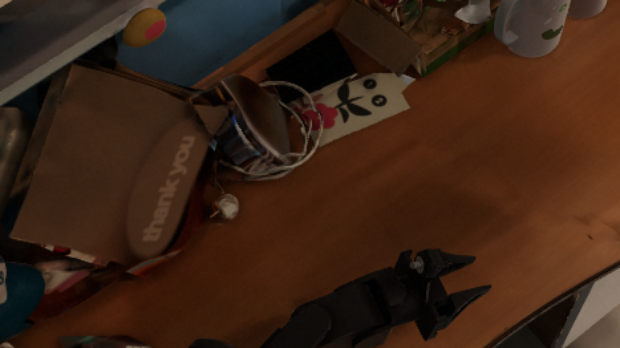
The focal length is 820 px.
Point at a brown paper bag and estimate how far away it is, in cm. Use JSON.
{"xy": [94, 174], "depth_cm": 116.1}
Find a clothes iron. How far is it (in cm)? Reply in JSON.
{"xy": [236, 108], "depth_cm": 114.7}
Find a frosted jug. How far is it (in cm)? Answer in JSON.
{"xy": [527, 35], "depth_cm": 130.4}
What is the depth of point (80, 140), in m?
1.14
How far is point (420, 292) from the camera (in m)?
1.00
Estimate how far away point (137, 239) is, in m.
1.22
